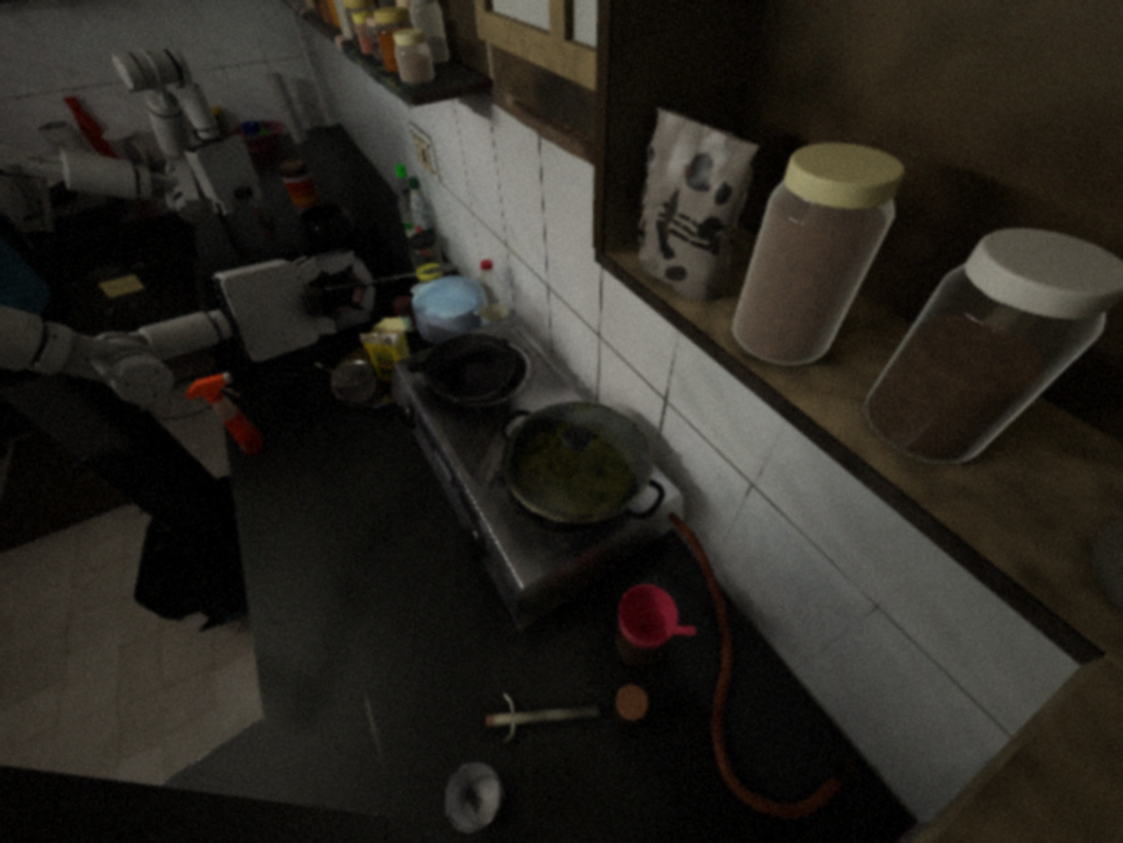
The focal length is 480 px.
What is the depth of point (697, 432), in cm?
76.0
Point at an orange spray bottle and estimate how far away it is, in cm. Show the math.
Position in the image: (246, 431)
Edge pixels: (220, 400), (258, 451)
Span in the image = sqrt((258 - 220)**2 + (451 - 400)**2) = 64 px
Actual span ~ 14.5 cm
Depth = focal length * actual span / span in the image = 480 * 14.5 / 64 = 108.8 cm
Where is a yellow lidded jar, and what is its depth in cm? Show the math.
Position in the image: (809, 248)
Edge pixels: (761, 224), (864, 276)
Span in the image = sqrt((864 - 761)**2 + (276 - 224)**2) = 115 px
Actual span ~ 7.7 cm
Depth = focal length * actual span / span in the image = 480 * 7.7 / 115 = 32.1 cm
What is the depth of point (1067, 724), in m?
0.220
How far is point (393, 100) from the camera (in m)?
1.495
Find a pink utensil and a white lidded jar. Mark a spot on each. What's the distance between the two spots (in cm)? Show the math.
Pink utensil: pixel (637, 624), depth ~ 77.5 cm
White lidded jar: pixel (972, 327), depth ~ 25.3 cm
Gap in the image plane ~ 38.7 cm
Depth gap = 77.5 - 25.3 = 52.2 cm
Distance = sqrt(gap in the image plane**2 + depth gap**2) = sqrt(38.7**2 + 52.2**2) = 65.0 cm
